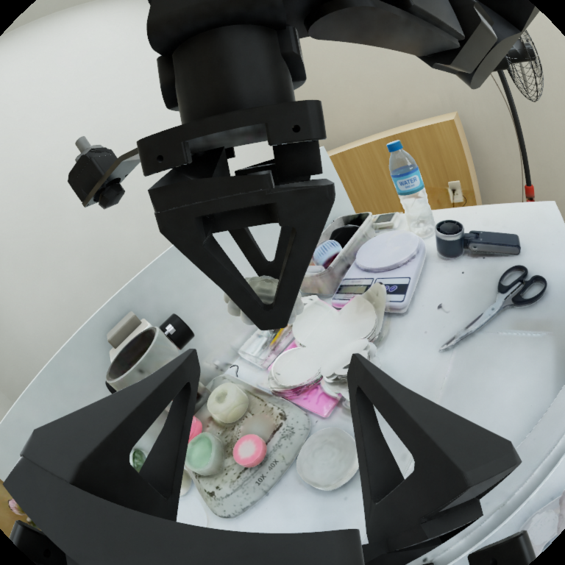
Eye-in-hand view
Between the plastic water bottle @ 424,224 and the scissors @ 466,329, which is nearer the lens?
The scissors
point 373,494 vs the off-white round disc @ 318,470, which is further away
The off-white round disc @ 318,470
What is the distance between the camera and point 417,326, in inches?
13.3 in
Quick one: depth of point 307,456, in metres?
0.243 m
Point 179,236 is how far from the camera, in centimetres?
9.1 cm
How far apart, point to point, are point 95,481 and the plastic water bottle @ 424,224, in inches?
23.0 in
